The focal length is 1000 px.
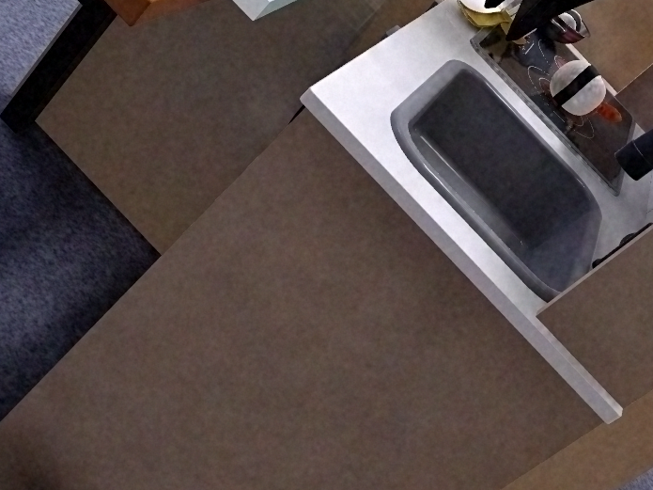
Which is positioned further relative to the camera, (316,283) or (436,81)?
(436,81)

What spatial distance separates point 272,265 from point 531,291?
0.167 meters

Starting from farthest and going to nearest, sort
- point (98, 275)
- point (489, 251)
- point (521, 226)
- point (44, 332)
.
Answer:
point (98, 275) > point (44, 332) > point (521, 226) > point (489, 251)

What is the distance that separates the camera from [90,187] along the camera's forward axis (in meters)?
1.462

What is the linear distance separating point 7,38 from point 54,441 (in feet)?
3.094

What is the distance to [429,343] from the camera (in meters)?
0.645

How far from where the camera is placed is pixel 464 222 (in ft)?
2.071

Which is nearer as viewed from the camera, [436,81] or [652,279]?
[652,279]

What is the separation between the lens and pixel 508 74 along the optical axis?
0.892 m

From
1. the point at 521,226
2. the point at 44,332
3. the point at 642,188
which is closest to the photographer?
the point at 521,226

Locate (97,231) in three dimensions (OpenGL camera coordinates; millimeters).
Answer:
(-324, 19, -1412)

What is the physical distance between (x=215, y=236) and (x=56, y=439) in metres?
0.238

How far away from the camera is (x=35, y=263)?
50.78 inches

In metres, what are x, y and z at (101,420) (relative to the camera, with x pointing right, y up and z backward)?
(-0.170, -0.133, -0.762)

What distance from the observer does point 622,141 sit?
1019 millimetres

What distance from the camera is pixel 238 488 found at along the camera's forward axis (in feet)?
2.431

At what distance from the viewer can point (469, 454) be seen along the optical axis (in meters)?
0.665

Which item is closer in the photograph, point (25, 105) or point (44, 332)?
point (44, 332)

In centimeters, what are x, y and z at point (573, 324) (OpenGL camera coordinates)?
(14.9, -4.8, -60.9)

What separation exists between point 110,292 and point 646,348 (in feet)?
2.935

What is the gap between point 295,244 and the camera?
651 millimetres

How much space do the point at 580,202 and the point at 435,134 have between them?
0.432 ft

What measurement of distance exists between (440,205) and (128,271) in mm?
859
